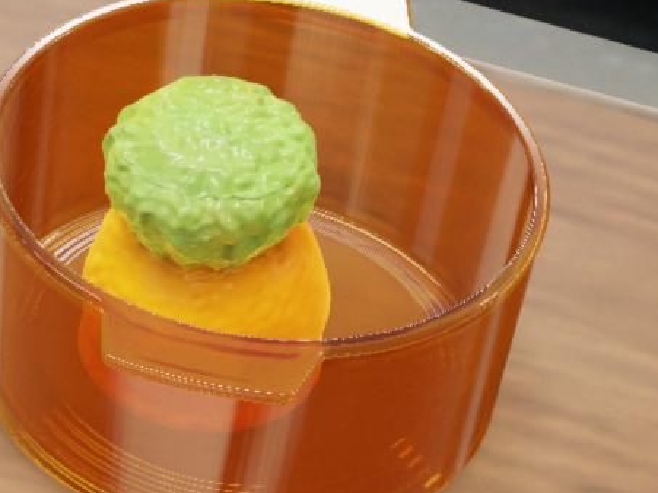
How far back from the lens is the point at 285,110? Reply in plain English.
The camera is 50.9 cm from the point at 285,110.
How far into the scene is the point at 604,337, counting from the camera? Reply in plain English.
It's about 55.3 cm away.
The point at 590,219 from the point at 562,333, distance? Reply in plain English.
Roughly 3.0 cm in a straight line.
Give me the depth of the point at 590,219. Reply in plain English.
Approximately 57.5 cm.
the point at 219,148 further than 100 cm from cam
No
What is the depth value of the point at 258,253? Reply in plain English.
About 51.0 cm.
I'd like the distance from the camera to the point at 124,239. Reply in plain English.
The camera is 51.4 cm from the point at 124,239.
